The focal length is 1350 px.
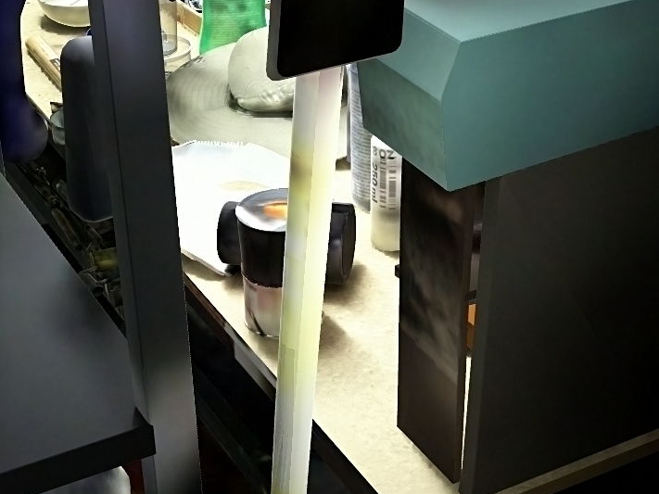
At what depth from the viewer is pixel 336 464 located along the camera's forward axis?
4.375ft

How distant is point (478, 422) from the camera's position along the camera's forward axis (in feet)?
3.870

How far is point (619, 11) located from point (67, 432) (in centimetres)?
52.5

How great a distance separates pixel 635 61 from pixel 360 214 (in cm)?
65.3

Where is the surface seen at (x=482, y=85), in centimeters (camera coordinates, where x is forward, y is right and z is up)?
(101.3, 11.5, 12.1)

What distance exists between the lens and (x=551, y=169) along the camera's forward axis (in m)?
1.084

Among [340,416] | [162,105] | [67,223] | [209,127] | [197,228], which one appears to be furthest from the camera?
[67,223]

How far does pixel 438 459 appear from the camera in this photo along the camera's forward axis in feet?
4.128

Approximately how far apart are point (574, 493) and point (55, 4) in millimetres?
1296

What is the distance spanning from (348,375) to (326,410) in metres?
0.062

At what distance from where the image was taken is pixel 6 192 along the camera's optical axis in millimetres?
1240

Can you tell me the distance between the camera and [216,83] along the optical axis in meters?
1.923

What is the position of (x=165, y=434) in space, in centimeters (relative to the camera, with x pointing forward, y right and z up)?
(94.9, -11.6, -13.2)

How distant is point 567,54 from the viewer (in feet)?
3.415

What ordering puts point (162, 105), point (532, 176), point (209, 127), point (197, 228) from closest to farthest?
point (162, 105) < point (532, 176) < point (197, 228) < point (209, 127)

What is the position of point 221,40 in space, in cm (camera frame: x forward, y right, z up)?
(212.3, -16.9, 32.6)

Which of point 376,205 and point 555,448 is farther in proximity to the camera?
point 376,205

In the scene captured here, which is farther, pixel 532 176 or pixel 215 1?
pixel 215 1

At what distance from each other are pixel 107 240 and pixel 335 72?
1158mm

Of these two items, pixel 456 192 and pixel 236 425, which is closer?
pixel 456 192

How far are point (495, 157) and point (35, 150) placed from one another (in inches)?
21.71

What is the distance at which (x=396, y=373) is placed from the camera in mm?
1398

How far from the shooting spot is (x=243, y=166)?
69.89 inches
